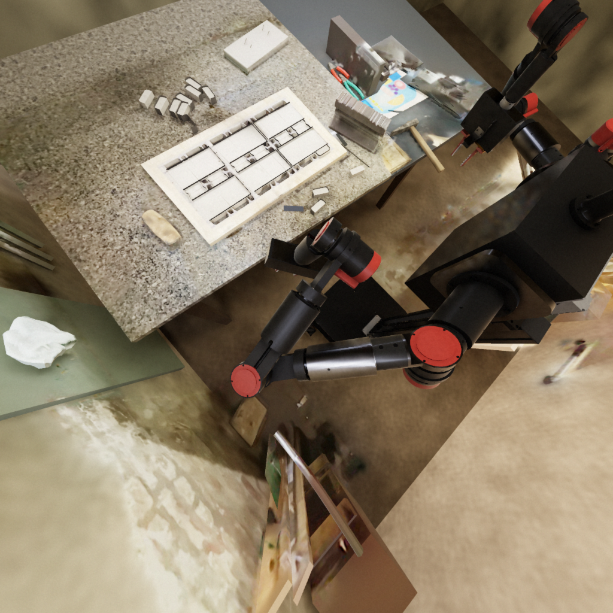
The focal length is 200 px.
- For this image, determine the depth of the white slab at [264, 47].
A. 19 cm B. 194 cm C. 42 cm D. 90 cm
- D
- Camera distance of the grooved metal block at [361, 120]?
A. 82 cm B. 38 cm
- A
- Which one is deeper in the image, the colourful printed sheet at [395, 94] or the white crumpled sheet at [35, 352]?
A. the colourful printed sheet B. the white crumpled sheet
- A
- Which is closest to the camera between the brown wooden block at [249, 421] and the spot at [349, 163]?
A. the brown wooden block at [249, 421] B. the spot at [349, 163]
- B
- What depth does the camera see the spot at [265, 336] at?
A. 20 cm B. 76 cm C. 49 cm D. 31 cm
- D
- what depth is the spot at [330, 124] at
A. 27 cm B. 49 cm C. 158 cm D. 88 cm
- D
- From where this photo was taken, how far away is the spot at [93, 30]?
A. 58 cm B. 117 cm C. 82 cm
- C
